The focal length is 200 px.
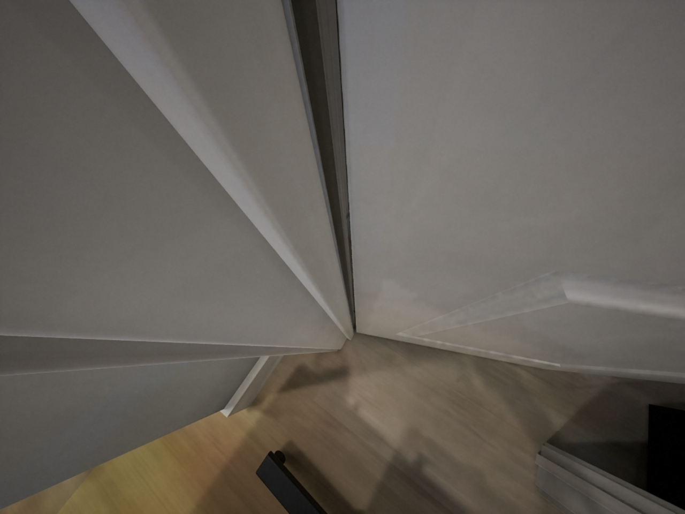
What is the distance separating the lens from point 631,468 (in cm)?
66.9

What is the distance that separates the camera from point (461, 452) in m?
0.71

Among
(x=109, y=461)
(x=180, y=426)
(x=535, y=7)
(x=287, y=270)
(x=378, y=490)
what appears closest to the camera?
(x=535, y=7)

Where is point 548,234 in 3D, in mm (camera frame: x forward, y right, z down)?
(97, 100, -11)

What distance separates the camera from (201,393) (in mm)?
525

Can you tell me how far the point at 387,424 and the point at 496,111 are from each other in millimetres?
984

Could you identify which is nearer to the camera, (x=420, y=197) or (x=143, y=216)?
(x=143, y=216)

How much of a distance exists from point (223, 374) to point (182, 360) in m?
0.62

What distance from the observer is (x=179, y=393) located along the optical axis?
450mm

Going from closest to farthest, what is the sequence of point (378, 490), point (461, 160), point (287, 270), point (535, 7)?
point (535, 7) → point (461, 160) → point (287, 270) → point (378, 490)

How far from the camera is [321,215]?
0.325 feet

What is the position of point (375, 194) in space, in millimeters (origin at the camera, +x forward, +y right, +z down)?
(94, 15, -30)

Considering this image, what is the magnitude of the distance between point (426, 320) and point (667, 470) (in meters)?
1.07

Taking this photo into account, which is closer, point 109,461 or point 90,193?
point 90,193

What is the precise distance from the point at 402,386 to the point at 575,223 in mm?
909

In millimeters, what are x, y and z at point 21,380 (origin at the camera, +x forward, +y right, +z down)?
(217, -346, 133)

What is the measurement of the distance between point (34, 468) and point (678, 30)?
621mm

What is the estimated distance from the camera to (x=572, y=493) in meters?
0.57

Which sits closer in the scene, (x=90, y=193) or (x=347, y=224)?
(x=90, y=193)

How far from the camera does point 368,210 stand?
10.6 centimetres

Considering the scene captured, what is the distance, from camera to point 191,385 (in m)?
0.47

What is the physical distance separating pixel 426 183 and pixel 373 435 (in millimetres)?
968

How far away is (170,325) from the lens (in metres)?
0.07
